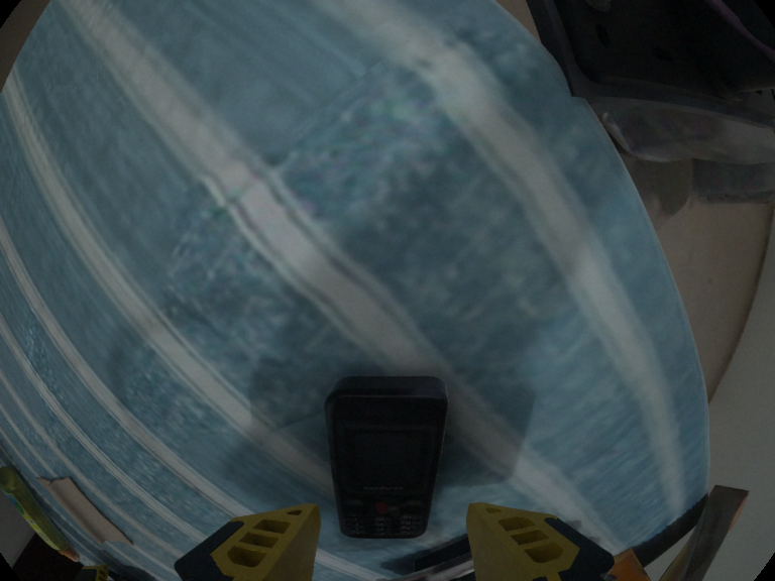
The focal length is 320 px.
<question>Would the gripper still be short of the creased tan sheet after advancing 7.3 centimetres in the direction it points?</question>
<answer>Nope.</answer>
<question>how far to the surface at 231,386 from the fingertips
(Unit: cm)</question>
<answer>8.8 centimetres.</answer>
<question>How much should the claw move across and up or down to aim at the black keypad phone at 390,465 (cm)?</question>
<answer>0.2 centimetres to the left / 2.5 centimetres up.</answer>
<question>Which direction along the image's vertical axis must the gripper shift to point at the creased tan sheet?</question>
<answer>Down.</answer>
<question>Tool tip moves 5 centimetres along its heading. Still short of the surface at 441,544 afterwards?</question>
<answer>Nope.</answer>
<question>To aim at the surface at 441,544, where should the TCP go, across and up or down (cm)?</question>
<answer>3.2 centimetres to the right / 7.2 centimetres down.</answer>
<question>L/R offset to the creased tan sheet from the tips (cm)?</question>
<answer>27.3 centimetres to the left.</answer>
